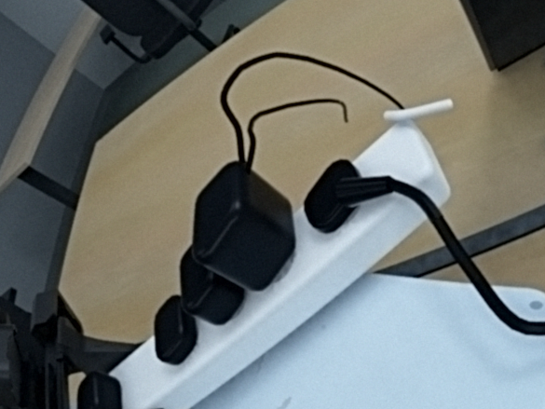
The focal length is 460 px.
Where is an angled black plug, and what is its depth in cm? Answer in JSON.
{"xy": [322, 206], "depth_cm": 25.7}
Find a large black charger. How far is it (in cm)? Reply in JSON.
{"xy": [232, 241], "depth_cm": 23.2}
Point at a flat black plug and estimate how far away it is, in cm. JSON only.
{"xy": [175, 321], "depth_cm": 26.5}
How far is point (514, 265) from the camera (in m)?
0.374
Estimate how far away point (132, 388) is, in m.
0.275
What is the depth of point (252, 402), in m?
0.273
